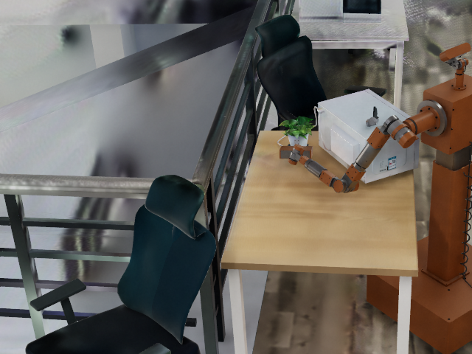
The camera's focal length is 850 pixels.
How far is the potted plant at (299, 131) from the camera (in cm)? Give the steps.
Real size ≈ 14.5 cm
Edge pixels: (287, 135), (314, 127)
Size in the image = √((314 - 287)² + (135 - 127)²) = 28 px
Depth = focal length × real size / size in the image = 850 × 14.5 / 28 = 440.2 cm
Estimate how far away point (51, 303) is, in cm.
361.9
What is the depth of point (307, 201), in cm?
399.7
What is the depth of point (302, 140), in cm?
428.7
